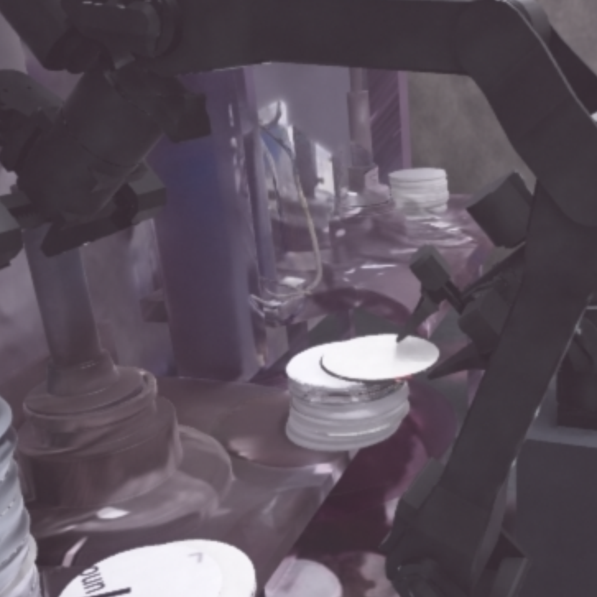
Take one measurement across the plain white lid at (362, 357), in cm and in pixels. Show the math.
True span ≈ 13.5 cm
Opposite edges: (322, 357), (437, 357)
Span in pixels = 437 − 322 = 115 px
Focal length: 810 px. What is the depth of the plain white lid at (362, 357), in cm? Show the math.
Depth = focal length × true span ÷ span in pixels = 810 × 13.5 ÷ 115 = 95.1 cm
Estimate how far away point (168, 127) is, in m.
0.477
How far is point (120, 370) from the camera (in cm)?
83.8
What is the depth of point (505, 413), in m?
0.456
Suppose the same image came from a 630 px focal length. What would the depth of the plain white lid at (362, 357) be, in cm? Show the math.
Depth = focal length × true span ÷ span in pixels = 630 × 13.5 ÷ 115 = 74.0 cm
